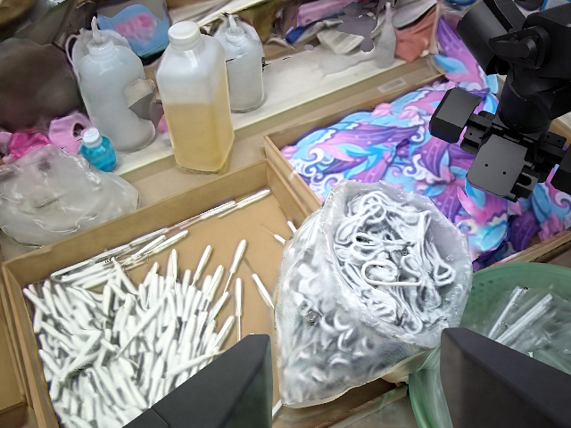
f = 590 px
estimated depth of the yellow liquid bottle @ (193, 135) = 794mm
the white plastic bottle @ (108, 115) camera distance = 836mm
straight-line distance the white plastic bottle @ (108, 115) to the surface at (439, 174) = 473mm
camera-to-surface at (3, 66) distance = 787mm
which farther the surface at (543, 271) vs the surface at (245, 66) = The surface at (245, 66)
